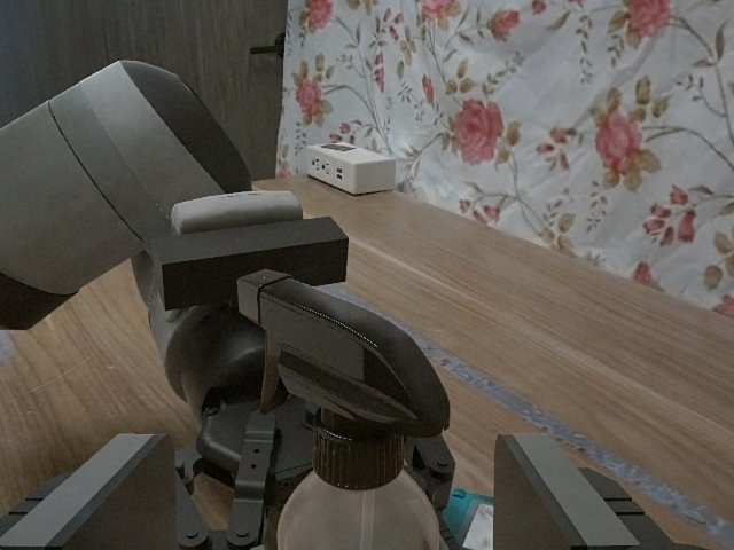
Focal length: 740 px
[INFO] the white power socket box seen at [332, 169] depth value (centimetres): 106.6
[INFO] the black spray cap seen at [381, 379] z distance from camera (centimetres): 22.8
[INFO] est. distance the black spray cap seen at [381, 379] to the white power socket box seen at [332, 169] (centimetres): 86.0
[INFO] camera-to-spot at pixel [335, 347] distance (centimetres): 23.9
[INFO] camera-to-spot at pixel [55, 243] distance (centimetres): 38.1
